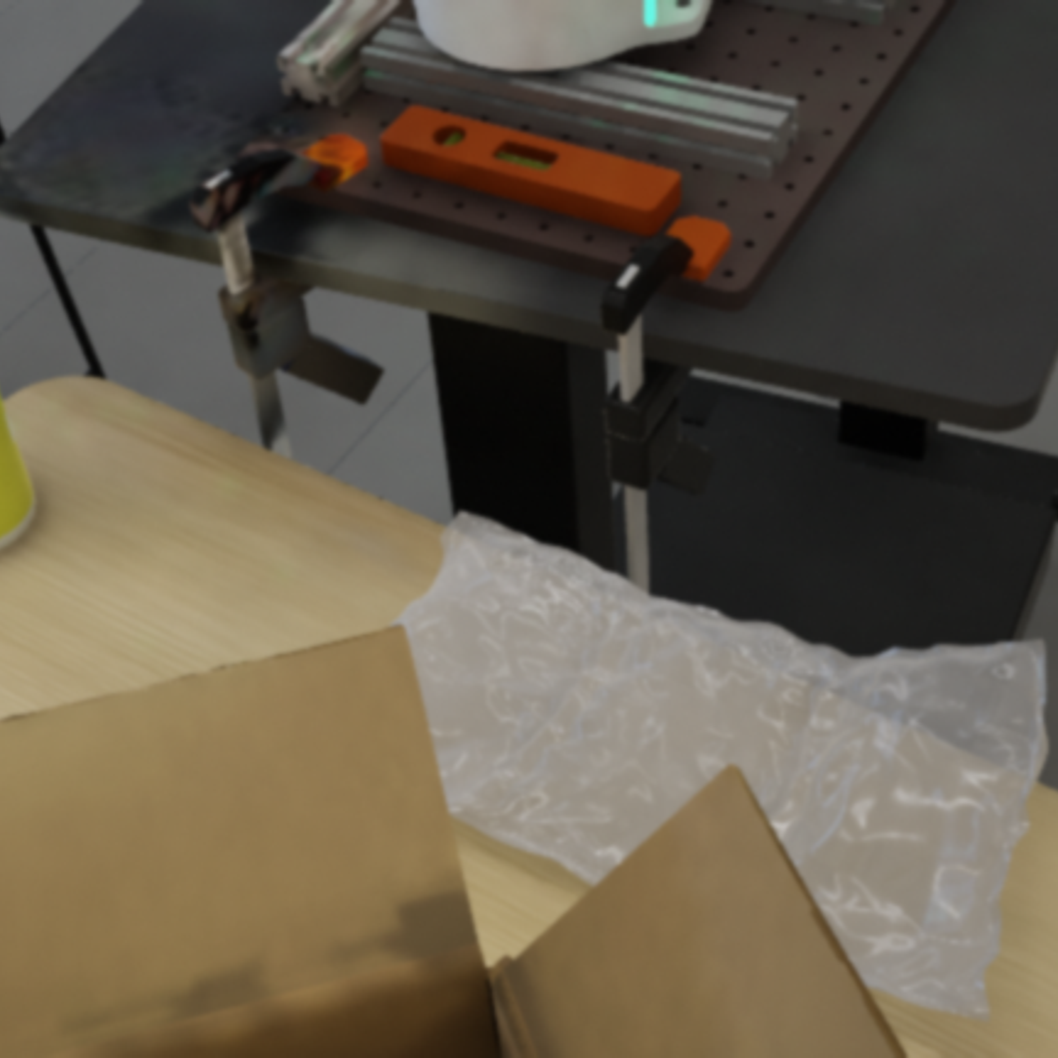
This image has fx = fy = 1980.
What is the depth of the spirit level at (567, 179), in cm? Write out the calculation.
Physical size ≈ 16.9 cm
Edges: (382, 132), (678, 207)
Apparent size = sqrt((678 - 382)^2 + (207 - 132)^2) = 305 px
Distance = focal length * physical size / apparent size = 1980 * 16.9 / 305 = 109.7 cm
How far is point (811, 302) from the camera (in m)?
0.971
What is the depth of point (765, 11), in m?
1.133
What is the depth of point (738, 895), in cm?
51.3
